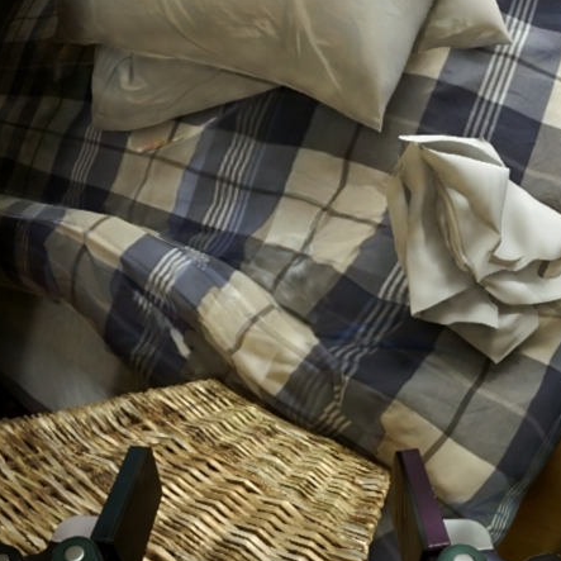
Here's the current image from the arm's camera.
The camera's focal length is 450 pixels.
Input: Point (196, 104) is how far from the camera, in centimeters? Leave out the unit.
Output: 66.3
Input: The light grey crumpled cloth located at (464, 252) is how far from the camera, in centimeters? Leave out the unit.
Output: 47.0
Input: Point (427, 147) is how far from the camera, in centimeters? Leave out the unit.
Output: 44.1
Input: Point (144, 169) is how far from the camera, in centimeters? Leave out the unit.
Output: 71.3
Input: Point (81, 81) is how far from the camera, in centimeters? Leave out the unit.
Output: 79.1
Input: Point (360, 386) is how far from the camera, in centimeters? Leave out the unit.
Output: 52.6
